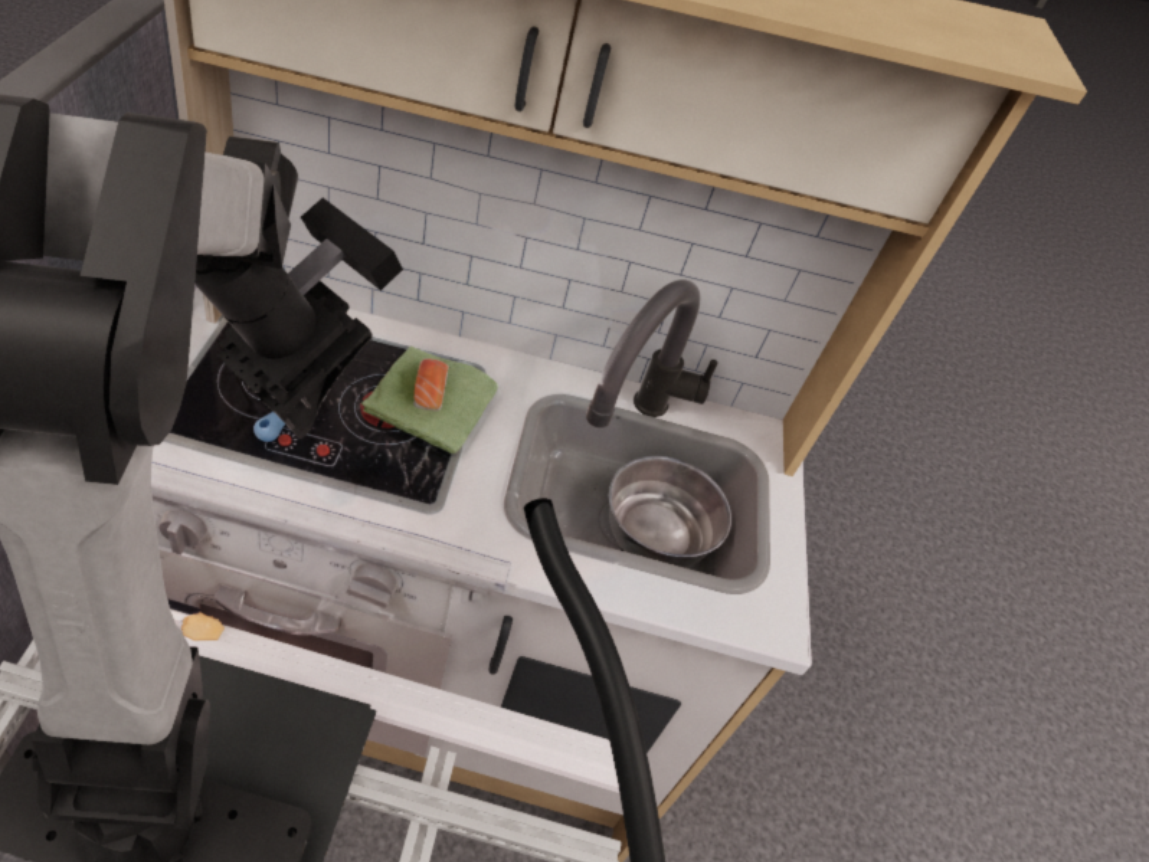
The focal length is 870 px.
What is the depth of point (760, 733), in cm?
134.8
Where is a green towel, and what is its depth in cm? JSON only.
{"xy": [467, 379], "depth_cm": 87.7}
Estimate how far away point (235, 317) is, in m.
0.62
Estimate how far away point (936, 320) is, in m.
2.15
